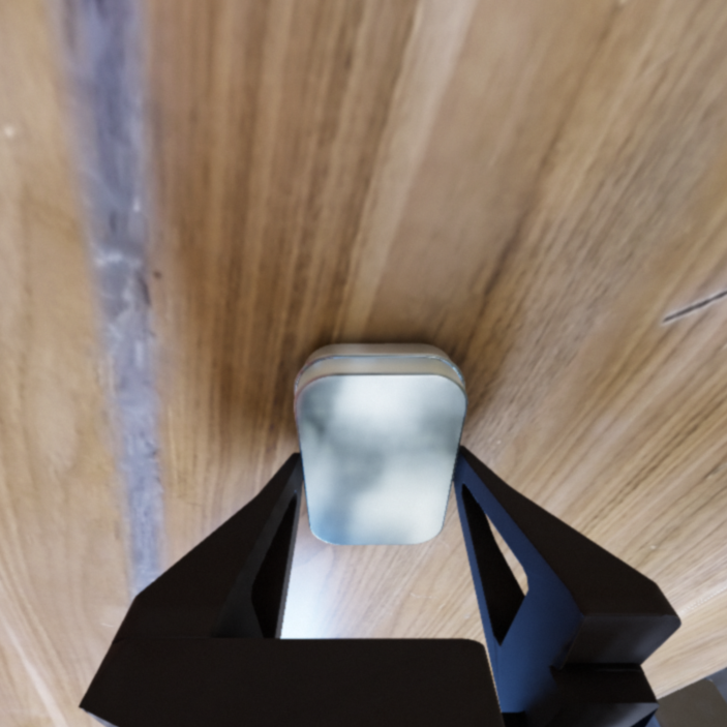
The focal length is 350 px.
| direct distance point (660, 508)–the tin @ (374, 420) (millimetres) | 173 |
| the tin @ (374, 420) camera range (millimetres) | 123 |
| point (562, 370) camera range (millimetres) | 139 |
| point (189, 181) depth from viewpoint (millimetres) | 103 |
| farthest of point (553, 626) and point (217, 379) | point (217, 379) |
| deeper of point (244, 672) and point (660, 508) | point (660, 508) |
